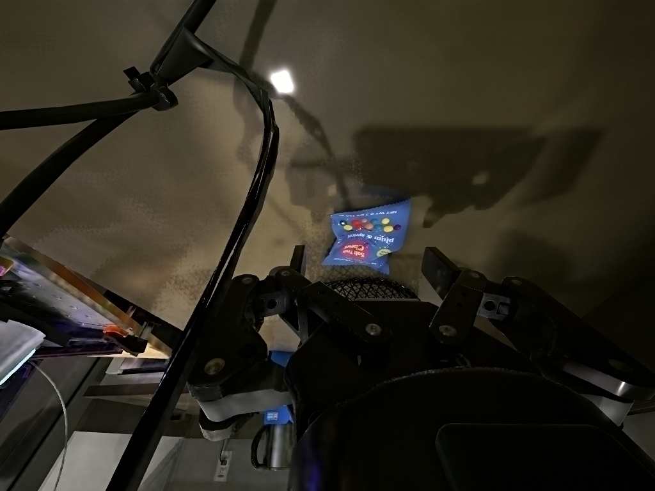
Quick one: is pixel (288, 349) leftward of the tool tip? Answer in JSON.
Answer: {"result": true}
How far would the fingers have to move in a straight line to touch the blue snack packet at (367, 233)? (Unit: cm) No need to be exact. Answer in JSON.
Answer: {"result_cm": 2}
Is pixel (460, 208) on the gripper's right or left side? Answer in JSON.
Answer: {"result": "right"}
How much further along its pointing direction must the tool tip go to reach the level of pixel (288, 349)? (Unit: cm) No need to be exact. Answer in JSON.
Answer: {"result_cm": 15}
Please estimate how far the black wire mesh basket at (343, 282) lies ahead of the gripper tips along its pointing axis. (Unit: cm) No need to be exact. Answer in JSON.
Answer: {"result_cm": 6}
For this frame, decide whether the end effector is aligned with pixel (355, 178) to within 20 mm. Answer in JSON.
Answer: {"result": false}
